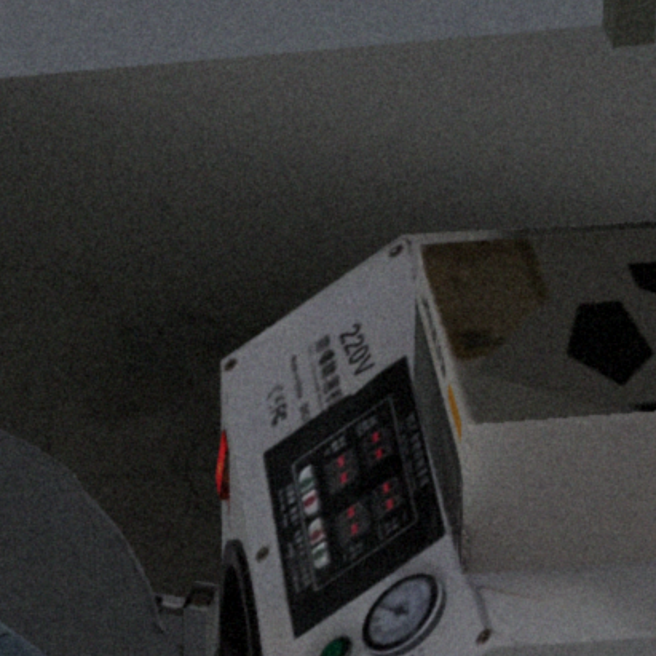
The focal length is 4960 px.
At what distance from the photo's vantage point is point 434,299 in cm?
202.1

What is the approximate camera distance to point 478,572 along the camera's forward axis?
1.994 m

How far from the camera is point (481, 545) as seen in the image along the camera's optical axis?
1986 mm

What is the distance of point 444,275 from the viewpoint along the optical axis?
2.035 m

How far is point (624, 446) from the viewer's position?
6.454 ft

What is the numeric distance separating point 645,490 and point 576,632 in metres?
0.064

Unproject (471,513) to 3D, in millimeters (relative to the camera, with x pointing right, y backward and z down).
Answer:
(57, -1976, 74)

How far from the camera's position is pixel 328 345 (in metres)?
2.181

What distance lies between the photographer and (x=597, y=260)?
2044mm

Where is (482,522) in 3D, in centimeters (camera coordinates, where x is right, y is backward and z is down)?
(6.2, -197.9, 7.8)

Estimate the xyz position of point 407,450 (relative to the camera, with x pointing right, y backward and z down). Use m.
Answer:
(0.034, -2.089, 0.052)

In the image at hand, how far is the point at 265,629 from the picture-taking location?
6.791 feet

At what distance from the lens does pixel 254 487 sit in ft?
7.037

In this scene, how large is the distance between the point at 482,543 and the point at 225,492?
26.2cm
